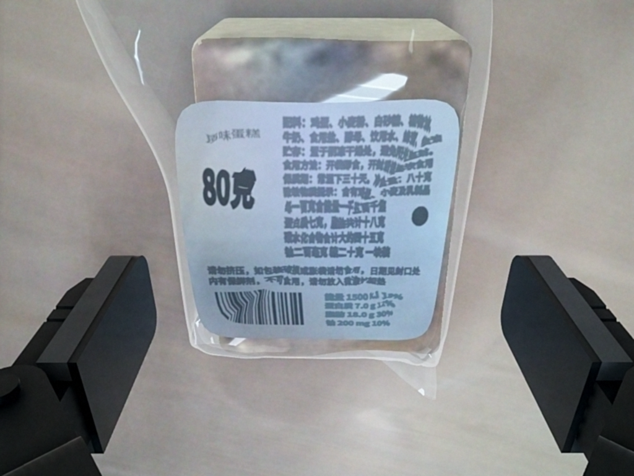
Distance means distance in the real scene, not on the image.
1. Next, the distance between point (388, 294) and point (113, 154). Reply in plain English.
My estimate is 10.3 cm.
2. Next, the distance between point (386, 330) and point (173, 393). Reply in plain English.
My estimate is 12.3 cm.
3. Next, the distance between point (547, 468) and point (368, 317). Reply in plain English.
My estimate is 17.2 cm.
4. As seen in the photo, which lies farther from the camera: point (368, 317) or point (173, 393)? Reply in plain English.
Probably point (173, 393).
